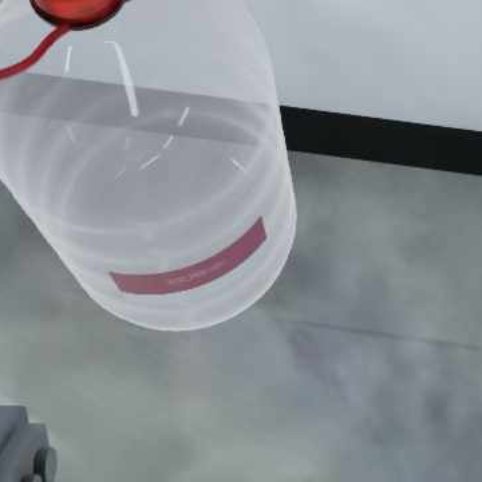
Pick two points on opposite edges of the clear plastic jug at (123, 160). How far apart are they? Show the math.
Real size ≈ 25.6 cm
Opposite edges: (2, 181), (283, 133)
Apparent size = sqrt((283 - 2)^2 + (181 - 133)^2) = 285 px
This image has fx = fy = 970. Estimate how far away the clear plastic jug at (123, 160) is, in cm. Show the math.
Depth = focal length * real size / apparent size = 970 * 25.6 / 285 = 87.1 cm
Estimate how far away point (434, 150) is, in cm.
118.5
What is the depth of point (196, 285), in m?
0.99
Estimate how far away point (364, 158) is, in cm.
122.9
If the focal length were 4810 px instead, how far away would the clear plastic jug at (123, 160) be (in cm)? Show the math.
Depth = focal length * real size / apparent size = 4810 * 25.6 / 285 = 432.1 cm
